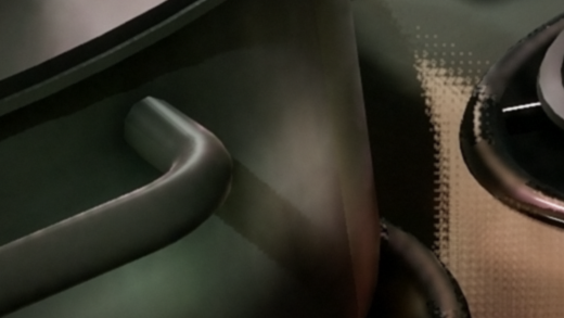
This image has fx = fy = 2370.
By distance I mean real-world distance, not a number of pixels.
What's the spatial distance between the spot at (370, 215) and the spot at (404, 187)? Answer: 10.0 centimetres
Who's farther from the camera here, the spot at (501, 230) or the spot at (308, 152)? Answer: the spot at (501, 230)
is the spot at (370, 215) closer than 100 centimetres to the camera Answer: yes
